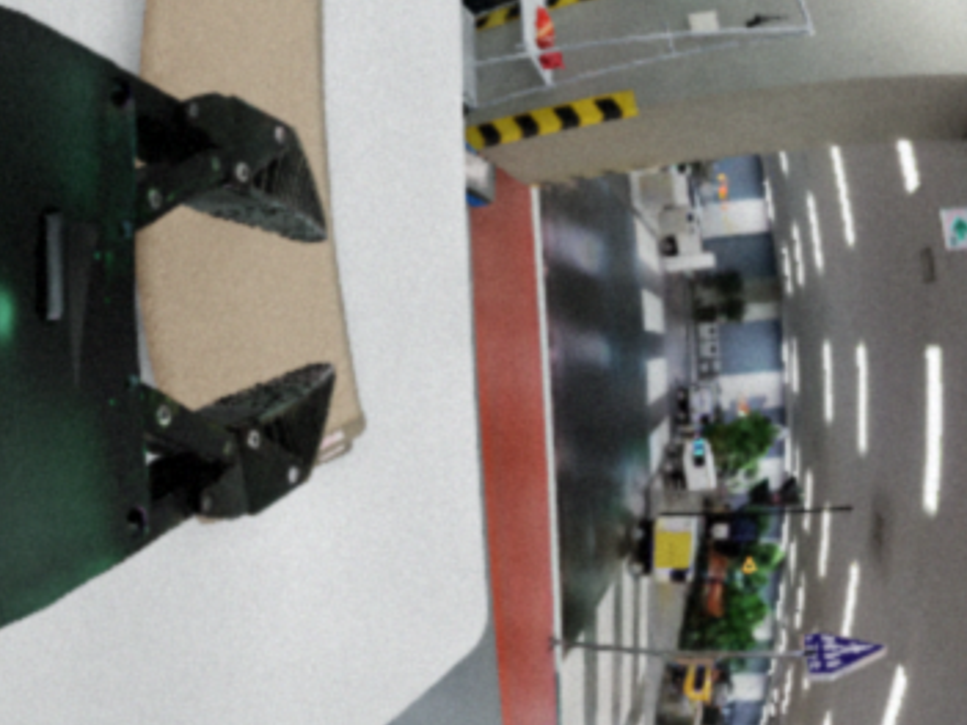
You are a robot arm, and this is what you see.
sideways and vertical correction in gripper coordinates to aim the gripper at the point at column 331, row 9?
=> left 4.1 inches, up 10.1 inches
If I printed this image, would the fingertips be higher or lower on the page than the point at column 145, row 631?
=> higher
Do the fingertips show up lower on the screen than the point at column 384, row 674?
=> no
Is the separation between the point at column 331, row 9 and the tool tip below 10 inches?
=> no
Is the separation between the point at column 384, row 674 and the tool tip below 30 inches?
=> yes
